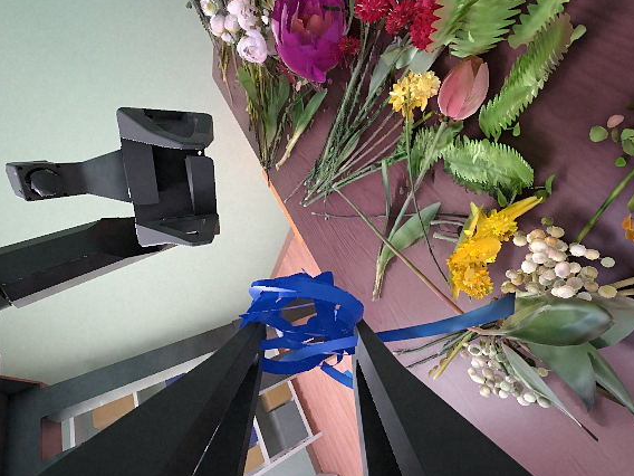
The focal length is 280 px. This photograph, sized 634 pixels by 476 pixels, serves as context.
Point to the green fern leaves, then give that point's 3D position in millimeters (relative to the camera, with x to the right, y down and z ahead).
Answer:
(528, 67), at (128, -104, 179)

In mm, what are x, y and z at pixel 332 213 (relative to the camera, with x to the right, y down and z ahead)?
(22, -39, 449)

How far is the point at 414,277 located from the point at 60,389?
0.54 m

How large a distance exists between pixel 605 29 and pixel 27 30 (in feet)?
3.81

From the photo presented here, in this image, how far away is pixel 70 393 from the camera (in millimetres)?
397

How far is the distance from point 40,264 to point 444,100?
0.56m

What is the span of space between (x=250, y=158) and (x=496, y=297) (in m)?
1.33

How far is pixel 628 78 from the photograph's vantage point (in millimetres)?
177

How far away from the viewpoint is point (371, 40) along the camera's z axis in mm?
303

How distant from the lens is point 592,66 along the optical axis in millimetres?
188

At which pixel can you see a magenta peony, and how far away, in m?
(309, 54), 0.319 m

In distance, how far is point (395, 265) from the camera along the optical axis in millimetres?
358

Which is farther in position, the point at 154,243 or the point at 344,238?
the point at 344,238

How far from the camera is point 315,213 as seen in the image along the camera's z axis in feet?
1.59

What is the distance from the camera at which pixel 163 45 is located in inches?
34.17

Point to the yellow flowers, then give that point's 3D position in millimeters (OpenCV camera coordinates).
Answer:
(462, 269), at (112, 25, 223)

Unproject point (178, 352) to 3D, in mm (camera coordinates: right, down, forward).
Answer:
(-250, 203, 480)

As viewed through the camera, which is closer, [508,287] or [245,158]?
[508,287]

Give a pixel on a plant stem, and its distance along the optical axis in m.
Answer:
(403, 56), 0.267 m

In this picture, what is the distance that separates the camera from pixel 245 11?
1.247ft

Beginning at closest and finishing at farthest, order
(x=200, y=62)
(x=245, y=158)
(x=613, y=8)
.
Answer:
(x=613, y=8) < (x=200, y=62) < (x=245, y=158)
